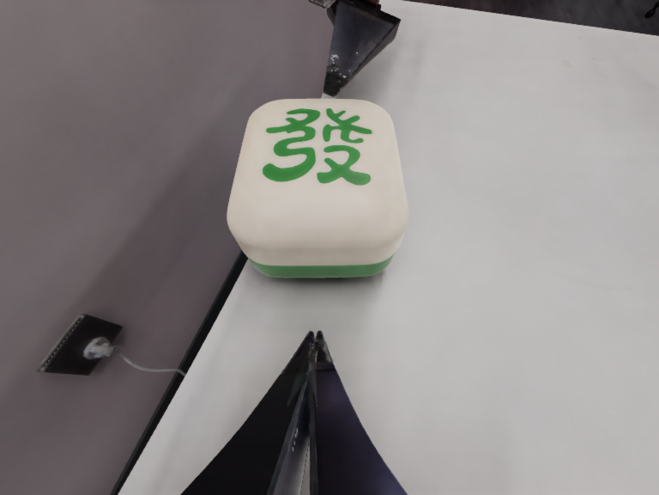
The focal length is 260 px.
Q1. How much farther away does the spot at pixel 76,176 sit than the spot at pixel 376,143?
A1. Roughly 25.2 cm farther from the camera.

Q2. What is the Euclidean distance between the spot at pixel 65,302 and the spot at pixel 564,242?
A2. The distance is about 59.7 cm.

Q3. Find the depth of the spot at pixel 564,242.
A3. Looks like 16.8 cm.

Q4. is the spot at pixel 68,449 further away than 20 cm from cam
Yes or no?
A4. Yes

